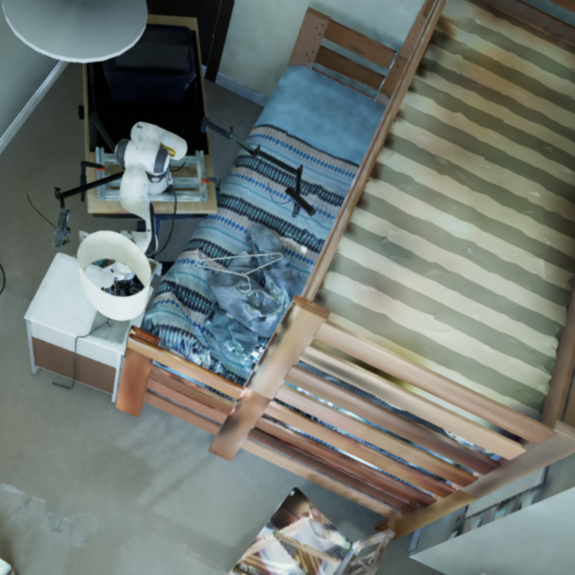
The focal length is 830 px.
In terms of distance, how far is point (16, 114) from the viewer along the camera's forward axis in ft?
15.483

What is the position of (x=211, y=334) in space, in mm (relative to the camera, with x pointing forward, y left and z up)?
(3831, 352, -216)

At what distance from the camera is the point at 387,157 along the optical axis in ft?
11.131

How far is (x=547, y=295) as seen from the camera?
3282 millimetres

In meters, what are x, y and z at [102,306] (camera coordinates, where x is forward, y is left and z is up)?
(3.218, 0.717, -0.075)

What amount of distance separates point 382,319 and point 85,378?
67.22 inches

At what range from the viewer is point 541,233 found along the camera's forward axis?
3.404 m

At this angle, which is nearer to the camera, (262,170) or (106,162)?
(106,162)

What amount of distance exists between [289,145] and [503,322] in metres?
1.754

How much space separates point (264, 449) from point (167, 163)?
1.433 meters

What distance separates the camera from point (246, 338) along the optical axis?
385.5 cm

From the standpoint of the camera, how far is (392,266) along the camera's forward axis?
3162 millimetres

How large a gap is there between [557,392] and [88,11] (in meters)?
2.044

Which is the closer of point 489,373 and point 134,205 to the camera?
point 489,373

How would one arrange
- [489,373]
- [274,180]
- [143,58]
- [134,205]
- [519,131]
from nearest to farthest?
[489,373], [134,205], [519,131], [143,58], [274,180]

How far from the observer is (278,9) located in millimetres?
4628

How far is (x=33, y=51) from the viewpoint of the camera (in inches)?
178.45
